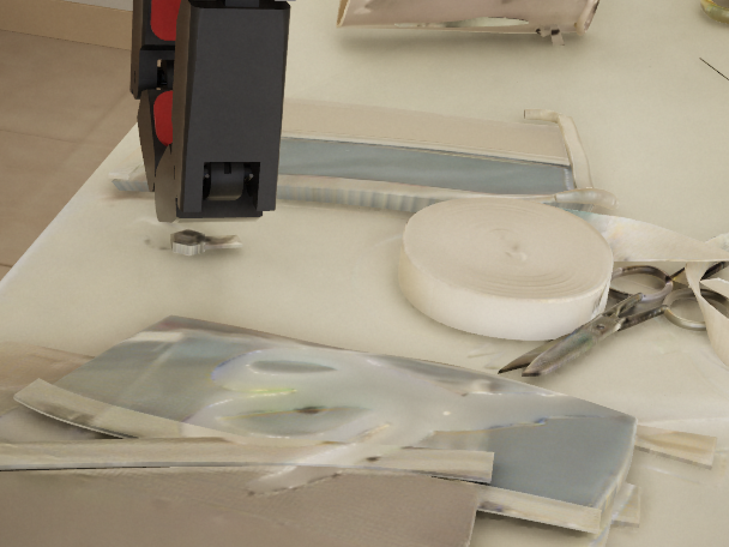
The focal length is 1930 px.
<question>Depth order question: does the surface at (x=172, y=490) come after the small metallic fastener at (x=197, y=239) going away from the camera? True or false?</question>
<answer>false</answer>
<question>Depth order question: does the surface at (x=296, y=523) come after the metal scissors at (x=598, y=326) going away from the camera? True or false?</question>
<answer>false</answer>
<question>Could you estimate how far the surface at (x=413, y=458) is from the camera?</question>
<answer>Approximately 71.8 centimeters.</answer>
